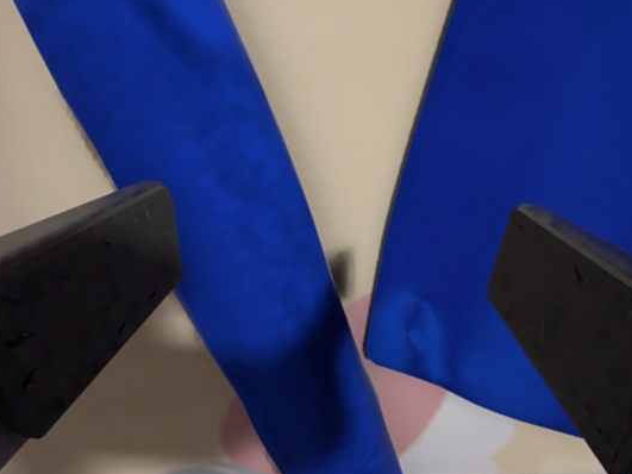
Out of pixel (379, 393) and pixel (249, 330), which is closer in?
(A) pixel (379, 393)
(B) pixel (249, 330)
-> (B) pixel (249, 330)
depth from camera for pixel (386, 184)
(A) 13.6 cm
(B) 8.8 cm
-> (A) 13.6 cm
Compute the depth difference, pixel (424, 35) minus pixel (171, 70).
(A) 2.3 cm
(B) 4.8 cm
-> (A) 2.3 cm
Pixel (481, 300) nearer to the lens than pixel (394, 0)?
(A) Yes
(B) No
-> (B) No
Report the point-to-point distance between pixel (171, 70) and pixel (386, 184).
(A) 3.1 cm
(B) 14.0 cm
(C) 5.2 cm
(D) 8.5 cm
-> (D) 8.5 cm
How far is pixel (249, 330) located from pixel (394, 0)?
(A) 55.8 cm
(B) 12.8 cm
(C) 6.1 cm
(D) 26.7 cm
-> (B) 12.8 cm
